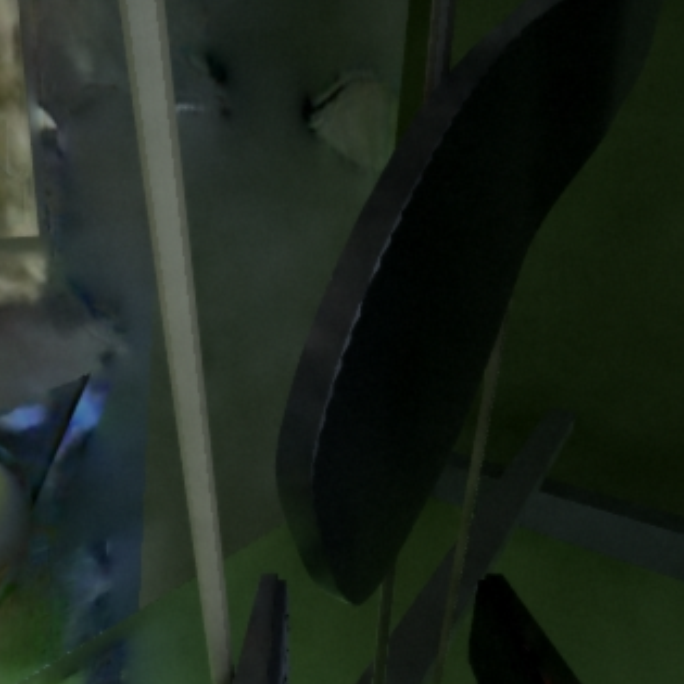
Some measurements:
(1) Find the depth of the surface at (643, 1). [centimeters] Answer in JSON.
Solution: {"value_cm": 20.9}
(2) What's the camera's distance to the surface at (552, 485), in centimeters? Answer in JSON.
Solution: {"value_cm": 52.7}
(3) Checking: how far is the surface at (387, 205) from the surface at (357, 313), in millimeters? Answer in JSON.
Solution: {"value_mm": 22}
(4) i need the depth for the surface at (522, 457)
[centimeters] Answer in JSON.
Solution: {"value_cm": 51.8}
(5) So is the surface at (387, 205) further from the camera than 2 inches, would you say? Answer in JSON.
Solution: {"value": true}
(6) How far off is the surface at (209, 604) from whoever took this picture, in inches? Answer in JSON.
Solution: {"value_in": 3.5}
